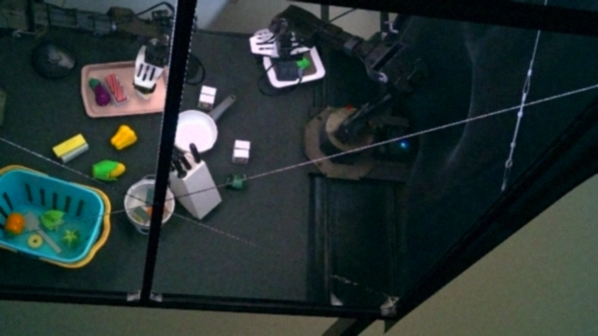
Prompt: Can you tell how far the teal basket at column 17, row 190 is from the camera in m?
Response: Around 1.99 metres

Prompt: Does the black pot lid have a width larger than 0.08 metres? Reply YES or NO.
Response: YES

